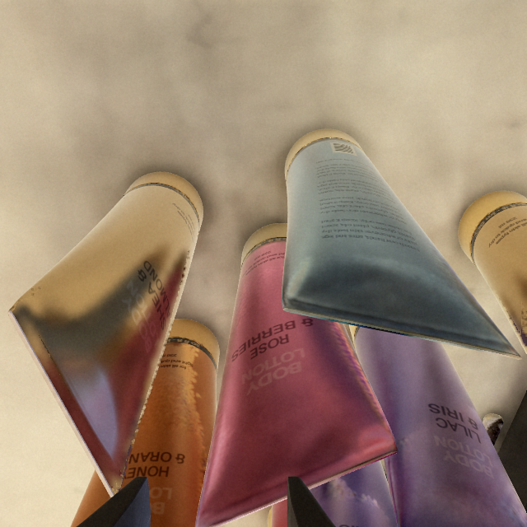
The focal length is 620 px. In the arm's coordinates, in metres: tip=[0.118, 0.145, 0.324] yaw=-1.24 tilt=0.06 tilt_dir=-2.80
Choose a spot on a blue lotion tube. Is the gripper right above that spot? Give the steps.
Blue lotion tube: at (370, 236)
Spot straight below the gripper: (243, 213)
Gap right in the image ~ 0.049 m
Gap up in the image ~ 0.040 m (as if seen from straight overhead; perspective puts the point's pixel below the landing spot)
Image right, in the arm's axes = (cos(yaw), sin(yaw)) = (cos(-1.24), sin(-1.24)) = (0.325, -0.946)
Image up, in the arm's axes = (-sin(yaw), cos(yaw)) = (0.946, 0.325)
Move = gap right * image right + gap up * image up = 0.049 * (0.325, -0.946) + 0.040 * (0.946, 0.325) = (0.054, -0.033) m
Goal = tip + move = (0.118, 0.145) + (0.054, -0.033) = (0.172, 0.112) m
Length of the move = sqrt(0.054**2 + (-0.033)**2) = 0.063 m
Lined up (within 0.02 m)? 0.063 >= 0.02, so no
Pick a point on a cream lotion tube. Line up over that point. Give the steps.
Cream lotion tube: at (110, 358)
Spot straight below the gripper: (243, 213)
Gap right in the image ~ -0.040 m
Gap up in the image ~ 0.006 m (as if seen from straight overhead; perspective puts the point's pixel below the landing spot)
Image right, in the arm's axes = (cos(yaw), sin(yaw)) = (cos(-1.24), sin(-1.24)) = (0.325, -0.946)
Image up, in the arm's axes = (-sin(yaw), cos(yaw)) = (0.946, 0.325)
Move = gap right * image right + gap up * image up = -0.040 * (0.325, -0.946) + 0.006 * (0.946, 0.325) = (-0.007, 0.040) m
Goal = tip + move = (0.118, 0.145) + (-0.007, 0.040) = (0.111, 0.185) m
Length of the move = sqrt((-0.007)**2 + 0.040**2) = 0.041 m
Already lined up (within 0.02 m)? 0.041 >= 0.02, so no
